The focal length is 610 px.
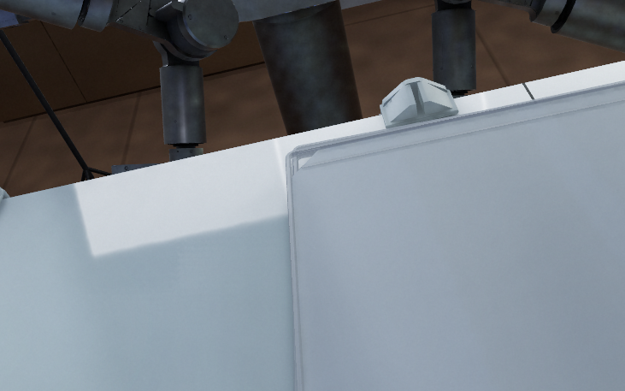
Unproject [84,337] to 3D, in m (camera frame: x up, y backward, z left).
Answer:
(-0.092, -0.396, 0.147)

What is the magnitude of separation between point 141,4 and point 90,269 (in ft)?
0.979

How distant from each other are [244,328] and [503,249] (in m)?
0.163

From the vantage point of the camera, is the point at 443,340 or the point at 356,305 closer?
the point at 443,340

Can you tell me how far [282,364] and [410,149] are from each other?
184mm

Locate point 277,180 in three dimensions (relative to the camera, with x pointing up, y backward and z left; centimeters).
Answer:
(1.1, -46.9, 2.7)

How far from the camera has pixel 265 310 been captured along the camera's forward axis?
37.9 centimetres

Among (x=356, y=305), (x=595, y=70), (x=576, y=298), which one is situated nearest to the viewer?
(x=576, y=298)

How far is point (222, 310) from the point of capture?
387 millimetres

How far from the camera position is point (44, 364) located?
38.7 cm

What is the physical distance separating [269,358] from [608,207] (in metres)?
0.222

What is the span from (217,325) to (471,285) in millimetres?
157

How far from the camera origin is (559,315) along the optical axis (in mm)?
317

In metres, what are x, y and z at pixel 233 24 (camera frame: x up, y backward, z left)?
(0.172, -0.622, 0.079)

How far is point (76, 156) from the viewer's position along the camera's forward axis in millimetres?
2162

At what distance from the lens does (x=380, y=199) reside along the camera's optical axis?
41.0 cm

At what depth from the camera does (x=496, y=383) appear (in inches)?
11.70

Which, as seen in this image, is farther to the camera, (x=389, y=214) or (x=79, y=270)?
(x=79, y=270)

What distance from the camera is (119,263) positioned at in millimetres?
440

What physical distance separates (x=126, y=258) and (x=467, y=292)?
0.797ft

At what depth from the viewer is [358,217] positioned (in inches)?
15.85

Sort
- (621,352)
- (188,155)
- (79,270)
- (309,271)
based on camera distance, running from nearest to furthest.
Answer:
(621,352)
(309,271)
(79,270)
(188,155)

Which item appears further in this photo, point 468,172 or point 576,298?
point 468,172
